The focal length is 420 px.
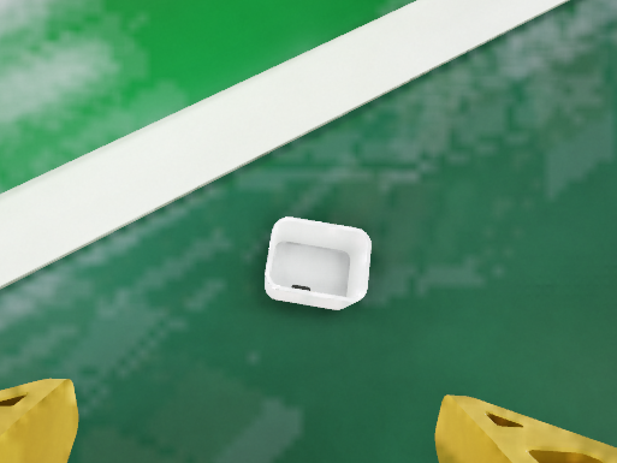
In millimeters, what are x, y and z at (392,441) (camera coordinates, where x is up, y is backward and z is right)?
(-85, -179, 33)

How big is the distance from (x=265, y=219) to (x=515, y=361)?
0.413 ft

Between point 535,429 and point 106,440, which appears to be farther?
point 106,440

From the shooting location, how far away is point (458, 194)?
215 millimetres

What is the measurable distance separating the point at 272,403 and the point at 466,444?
10.8 centimetres

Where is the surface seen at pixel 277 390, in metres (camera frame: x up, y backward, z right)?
(-0.066, -0.178, -0.014)

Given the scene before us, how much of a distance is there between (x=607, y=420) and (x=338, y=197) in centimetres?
14.6

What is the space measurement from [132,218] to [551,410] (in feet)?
0.654

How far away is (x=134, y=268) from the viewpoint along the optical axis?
18.4 cm

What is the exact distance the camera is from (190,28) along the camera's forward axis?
9.11 inches

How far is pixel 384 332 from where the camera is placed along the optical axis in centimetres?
19.1

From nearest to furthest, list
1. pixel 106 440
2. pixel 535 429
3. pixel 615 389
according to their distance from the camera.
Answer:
1. pixel 535 429
2. pixel 106 440
3. pixel 615 389

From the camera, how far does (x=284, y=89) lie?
21.6 cm

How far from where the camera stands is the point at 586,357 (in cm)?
20.0

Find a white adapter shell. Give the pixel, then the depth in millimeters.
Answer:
(308, 267), 192 millimeters

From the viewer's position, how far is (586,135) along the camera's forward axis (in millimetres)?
233

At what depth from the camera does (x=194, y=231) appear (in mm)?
192

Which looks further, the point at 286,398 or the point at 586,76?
the point at 586,76
